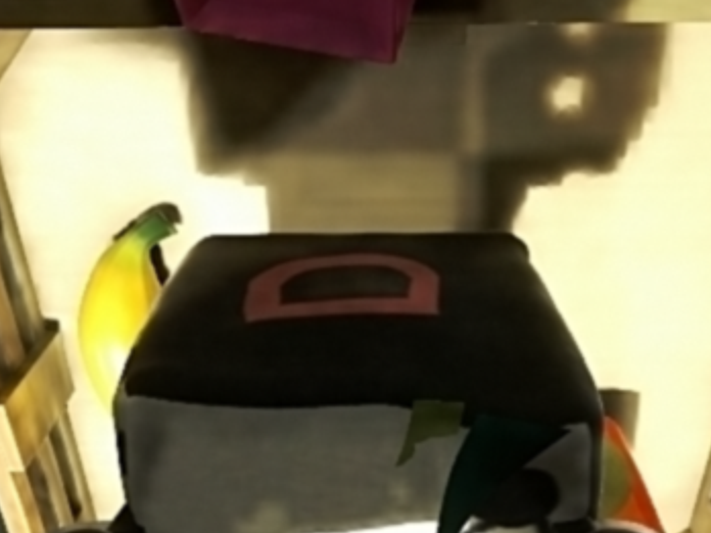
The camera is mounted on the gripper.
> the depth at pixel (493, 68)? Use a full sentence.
Looking through the camera, pixel (493, 68) is about 23.2 cm away.
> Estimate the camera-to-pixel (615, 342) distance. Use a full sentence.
The estimated depth of pixel (615, 342) from the camera is 27.8 cm.
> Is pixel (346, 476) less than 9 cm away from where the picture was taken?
No.
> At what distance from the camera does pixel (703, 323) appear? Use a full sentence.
The estimated depth of pixel (703, 323) from the camera is 27.4 cm.
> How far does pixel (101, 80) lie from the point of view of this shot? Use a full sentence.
The estimated depth of pixel (101, 80) from the camera is 23.7 cm.
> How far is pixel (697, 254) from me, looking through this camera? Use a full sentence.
In this image, the depth of pixel (697, 254) is roughly 26.1 cm.
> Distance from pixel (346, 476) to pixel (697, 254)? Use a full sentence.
A string stretched from pixel (697, 254) to pixel (346, 476) would measure 20.4 cm.
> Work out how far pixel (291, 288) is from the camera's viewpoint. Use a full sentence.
Pixel (291, 288) is at a depth of 13.9 cm.
